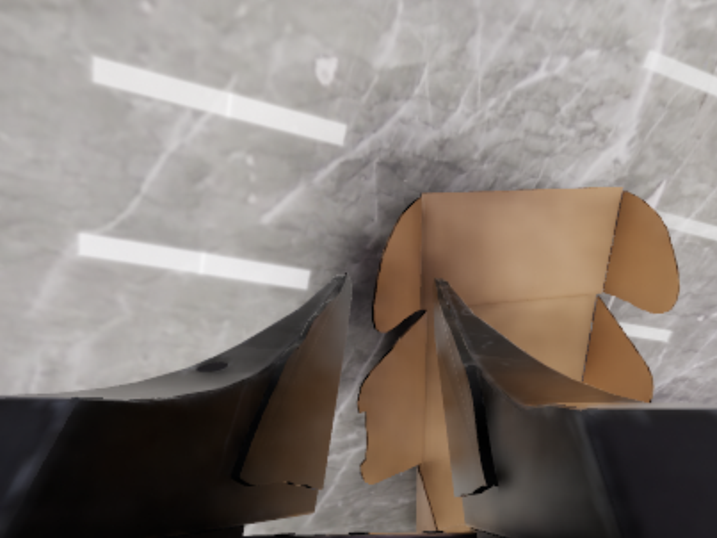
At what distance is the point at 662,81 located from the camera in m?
0.15

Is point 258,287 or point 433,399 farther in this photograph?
point 433,399

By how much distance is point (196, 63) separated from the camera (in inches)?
5.56

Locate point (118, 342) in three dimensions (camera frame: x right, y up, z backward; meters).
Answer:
(-0.105, -0.033, -0.178)

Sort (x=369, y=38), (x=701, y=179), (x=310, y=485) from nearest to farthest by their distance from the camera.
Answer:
(x=310, y=485), (x=369, y=38), (x=701, y=179)

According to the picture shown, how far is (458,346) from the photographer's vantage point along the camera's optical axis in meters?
0.08

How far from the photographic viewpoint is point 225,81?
0.14 m

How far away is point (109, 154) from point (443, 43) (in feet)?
0.46

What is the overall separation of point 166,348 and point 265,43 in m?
0.14

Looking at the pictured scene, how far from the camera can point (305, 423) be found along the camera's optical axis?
0.09 meters

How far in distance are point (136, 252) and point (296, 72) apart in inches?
3.97

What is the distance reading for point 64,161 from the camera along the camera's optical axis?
15.2 cm

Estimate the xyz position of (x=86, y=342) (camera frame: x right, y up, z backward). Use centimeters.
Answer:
(-11.7, -3.2, -17.7)

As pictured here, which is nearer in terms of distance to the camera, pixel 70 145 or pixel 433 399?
pixel 70 145

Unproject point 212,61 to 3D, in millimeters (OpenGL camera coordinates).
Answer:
(-53, 80, -141)

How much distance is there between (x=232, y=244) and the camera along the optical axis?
0.542ft

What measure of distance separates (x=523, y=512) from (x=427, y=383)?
0.499 ft

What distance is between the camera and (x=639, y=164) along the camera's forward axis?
0.16 m

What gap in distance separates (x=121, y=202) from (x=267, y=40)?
0.287ft

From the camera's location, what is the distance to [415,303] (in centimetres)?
17.3

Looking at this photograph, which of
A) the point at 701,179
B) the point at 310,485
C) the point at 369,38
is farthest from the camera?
the point at 701,179

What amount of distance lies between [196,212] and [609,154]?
0.20 m

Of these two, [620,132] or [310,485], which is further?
[620,132]
